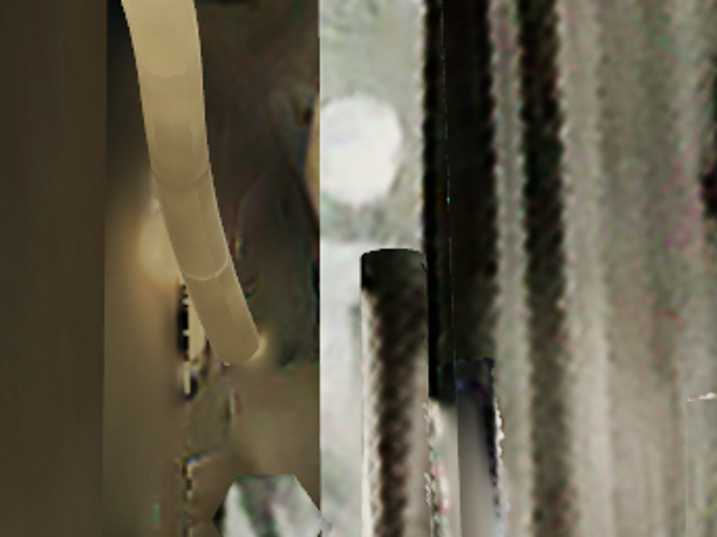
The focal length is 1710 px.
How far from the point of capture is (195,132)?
29.8 centimetres

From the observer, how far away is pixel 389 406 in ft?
0.974

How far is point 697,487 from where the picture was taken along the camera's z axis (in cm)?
29.0

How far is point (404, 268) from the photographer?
304 millimetres

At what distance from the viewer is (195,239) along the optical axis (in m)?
0.332

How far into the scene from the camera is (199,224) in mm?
328

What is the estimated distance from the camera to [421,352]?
0.302 m

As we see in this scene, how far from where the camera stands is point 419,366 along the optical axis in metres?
0.301

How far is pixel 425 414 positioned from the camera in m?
0.300
